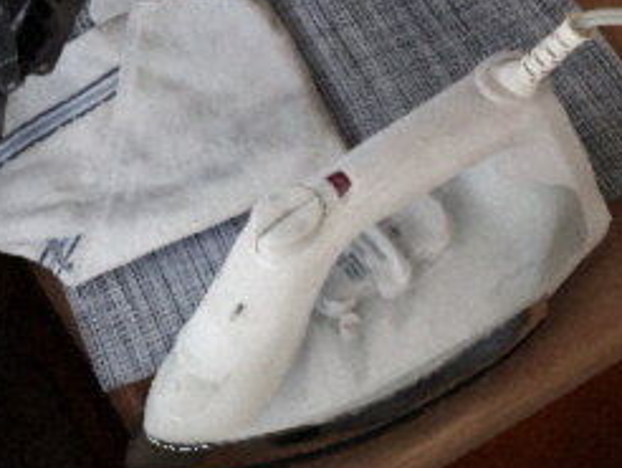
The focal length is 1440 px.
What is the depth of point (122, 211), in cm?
74.8
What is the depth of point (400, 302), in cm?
65.4
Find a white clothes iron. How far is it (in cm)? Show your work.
Pixel: (458, 216)
Edge pixels: (134, 433), (586, 156)
Span in pixels = sqrt((586 - 134)**2 + (433 - 156)**2) = 530 px
Real span ~ 23.7 cm
Distance = focal length * real span / span in pixels = 1440 * 23.7 / 530 = 64.4 cm
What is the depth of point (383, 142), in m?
0.609
